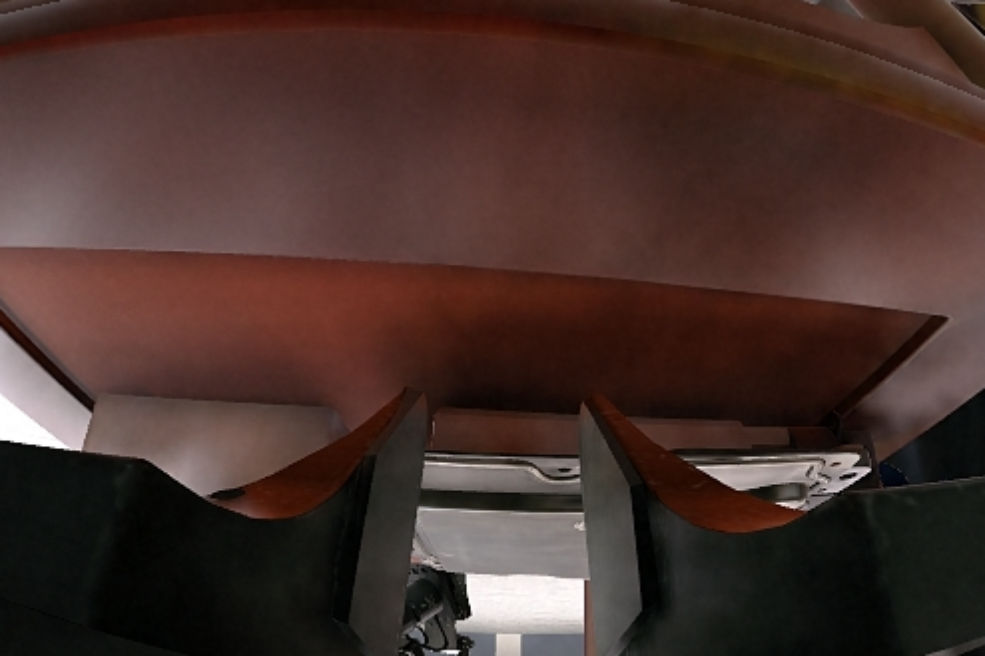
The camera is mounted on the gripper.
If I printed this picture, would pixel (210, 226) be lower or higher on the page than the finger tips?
In the picture, pixel (210, 226) appears higher than the finger tips.

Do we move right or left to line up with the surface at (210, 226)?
Looks like left.

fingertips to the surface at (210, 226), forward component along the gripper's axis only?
About 0.6 cm along the axis.

